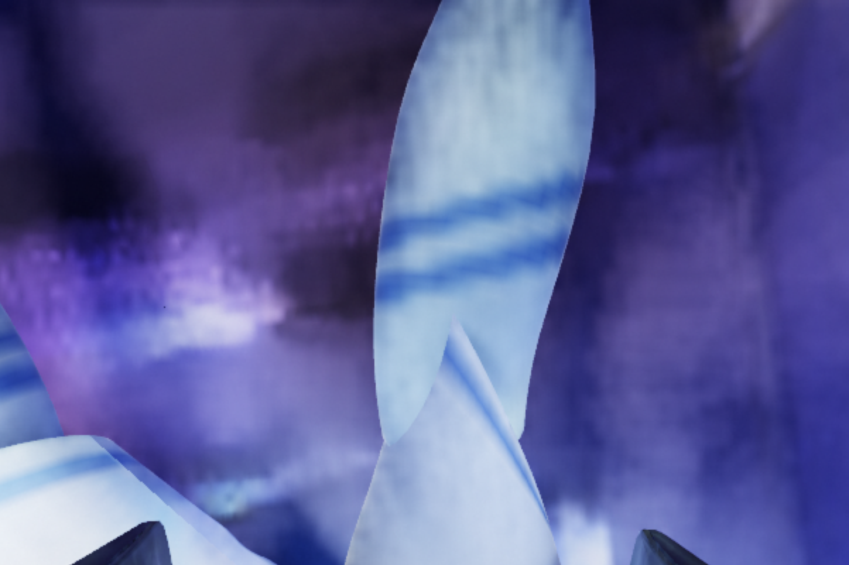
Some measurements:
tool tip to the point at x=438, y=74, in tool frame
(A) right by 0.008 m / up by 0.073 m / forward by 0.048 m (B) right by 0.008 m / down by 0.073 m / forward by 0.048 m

A

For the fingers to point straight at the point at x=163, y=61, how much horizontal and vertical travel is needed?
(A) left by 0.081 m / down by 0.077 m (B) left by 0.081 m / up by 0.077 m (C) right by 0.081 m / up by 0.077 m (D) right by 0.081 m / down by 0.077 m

B

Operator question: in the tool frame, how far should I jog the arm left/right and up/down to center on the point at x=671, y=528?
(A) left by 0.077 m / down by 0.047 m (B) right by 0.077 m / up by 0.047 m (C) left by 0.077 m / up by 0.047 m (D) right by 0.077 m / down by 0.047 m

D

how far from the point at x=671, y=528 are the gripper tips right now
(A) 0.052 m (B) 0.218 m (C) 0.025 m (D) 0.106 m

D

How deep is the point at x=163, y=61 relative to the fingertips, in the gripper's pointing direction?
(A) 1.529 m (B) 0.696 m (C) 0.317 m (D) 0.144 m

D

